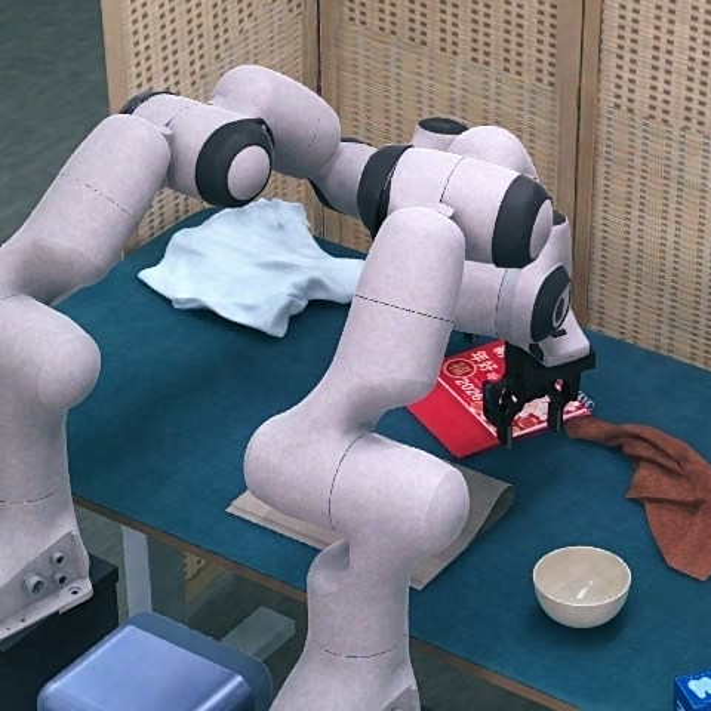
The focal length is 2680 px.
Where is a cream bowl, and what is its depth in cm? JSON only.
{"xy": [582, 581], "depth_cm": 326.1}
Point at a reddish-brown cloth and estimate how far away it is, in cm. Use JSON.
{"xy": [693, 513], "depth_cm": 339.4}
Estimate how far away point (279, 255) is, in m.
3.864
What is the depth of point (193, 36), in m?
3.957
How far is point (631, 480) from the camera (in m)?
3.457
